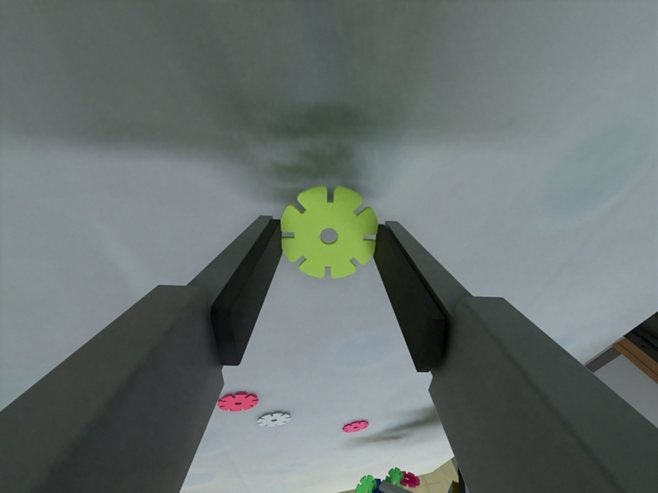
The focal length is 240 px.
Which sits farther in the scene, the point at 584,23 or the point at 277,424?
the point at 277,424

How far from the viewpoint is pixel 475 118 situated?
9.2 centimetres

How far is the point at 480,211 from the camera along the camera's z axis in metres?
0.121

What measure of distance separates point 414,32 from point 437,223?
0.078 meters

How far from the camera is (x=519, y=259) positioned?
148 mm

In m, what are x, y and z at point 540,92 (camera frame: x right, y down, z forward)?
(0.080, -0.059, 0.090)

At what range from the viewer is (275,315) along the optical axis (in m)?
0.144

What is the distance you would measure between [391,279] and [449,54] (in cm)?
7.8

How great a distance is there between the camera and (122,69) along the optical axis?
6.8cm

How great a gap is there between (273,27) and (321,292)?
0.114 m

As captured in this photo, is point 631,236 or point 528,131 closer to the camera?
point 528,131

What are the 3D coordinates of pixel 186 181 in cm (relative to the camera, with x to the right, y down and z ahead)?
(-5.4, -2.5, 9.0)

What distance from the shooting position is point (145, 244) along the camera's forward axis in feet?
0.336

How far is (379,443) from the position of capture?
360 millimetres

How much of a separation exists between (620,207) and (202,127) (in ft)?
0.711

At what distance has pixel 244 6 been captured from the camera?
0.212 feet

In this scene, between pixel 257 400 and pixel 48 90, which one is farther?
pixel 257 400

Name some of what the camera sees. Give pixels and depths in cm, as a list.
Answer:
- white snowflake block [262, 420]: 23.0 cm
- lime green snowflake block [351, 236]: 7.7 cm
- pinkish red snowflake block [251, 398]: 19.9 cm
